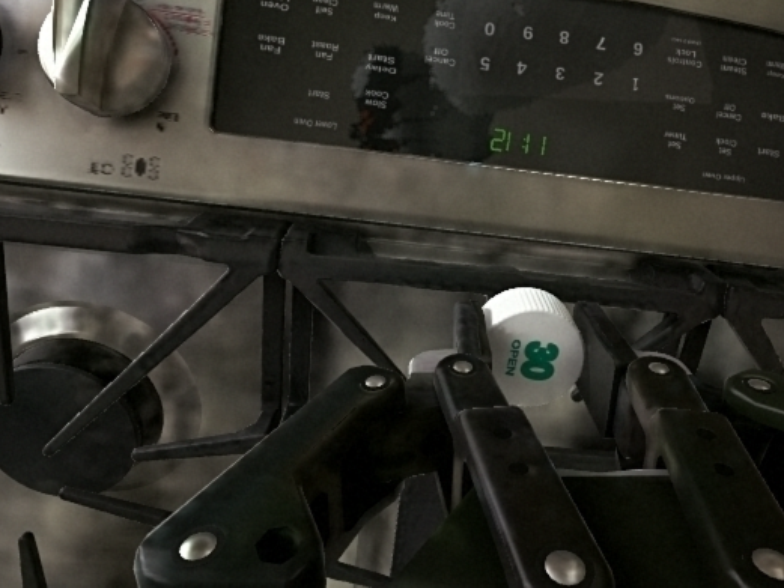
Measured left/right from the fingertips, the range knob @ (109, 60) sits 16.0 centimetres left.
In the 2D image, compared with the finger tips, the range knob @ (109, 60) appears higher.
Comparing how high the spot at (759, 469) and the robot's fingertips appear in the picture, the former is lower.
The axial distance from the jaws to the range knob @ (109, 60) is 11.6 centimetres.
